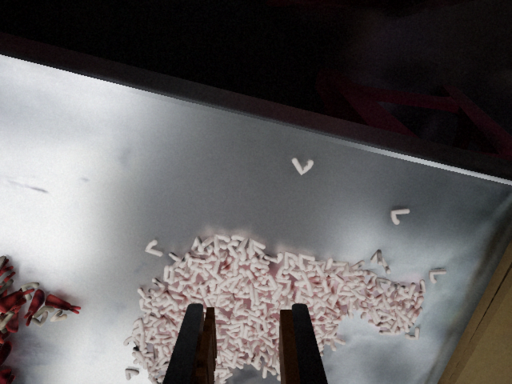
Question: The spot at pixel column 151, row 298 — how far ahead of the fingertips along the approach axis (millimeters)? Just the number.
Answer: 56

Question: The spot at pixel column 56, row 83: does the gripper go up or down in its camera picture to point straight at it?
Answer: up

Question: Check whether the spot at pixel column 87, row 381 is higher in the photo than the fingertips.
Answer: no

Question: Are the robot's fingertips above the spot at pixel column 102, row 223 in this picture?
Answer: no

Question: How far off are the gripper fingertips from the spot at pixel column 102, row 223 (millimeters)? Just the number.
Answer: 87

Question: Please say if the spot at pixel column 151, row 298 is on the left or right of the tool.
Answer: left

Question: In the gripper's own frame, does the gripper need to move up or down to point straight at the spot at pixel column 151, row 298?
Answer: down

